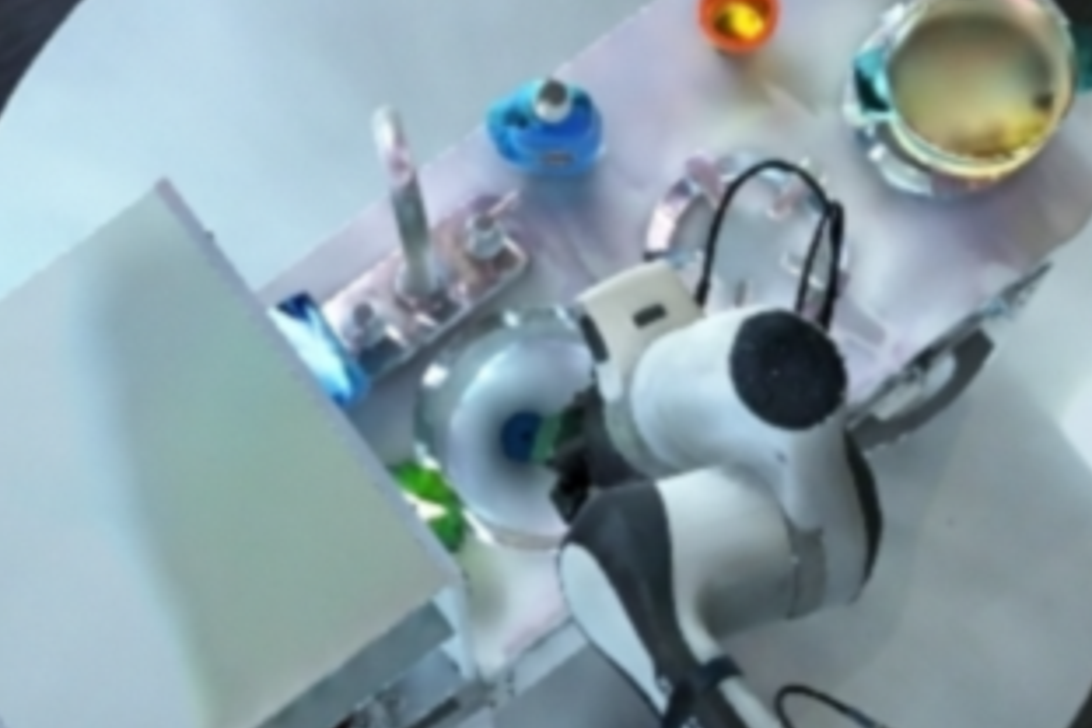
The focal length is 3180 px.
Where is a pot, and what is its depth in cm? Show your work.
Pixel: (1013, 85)
Edges: (903, 146), (1046, 3)
Size in the image = sqrt((1046 - 903)^2 + (146 - 3)^2) = 202 px
Actual size ≈ 13.2 cm
Depth = focal length * actual size / size in the image = 3180 * 13.2 / 202 = 207.8 cm
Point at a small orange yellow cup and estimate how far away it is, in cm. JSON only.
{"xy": [743, 15], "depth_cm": 218.0}
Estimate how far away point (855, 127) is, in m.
2.13
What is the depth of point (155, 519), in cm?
173.4
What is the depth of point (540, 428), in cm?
210.6
